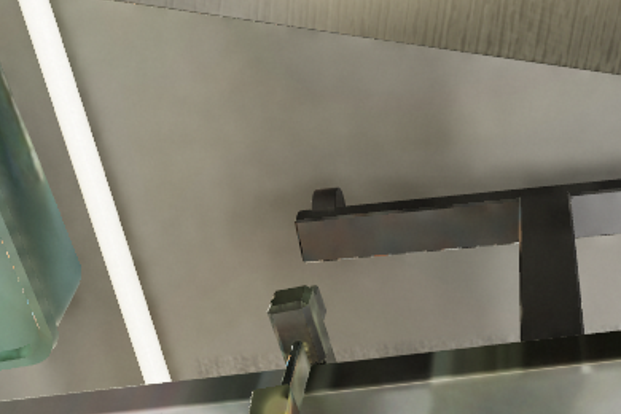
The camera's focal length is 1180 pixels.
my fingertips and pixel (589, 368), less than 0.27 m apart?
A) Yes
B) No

B)

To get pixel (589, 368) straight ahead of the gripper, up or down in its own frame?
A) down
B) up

A)

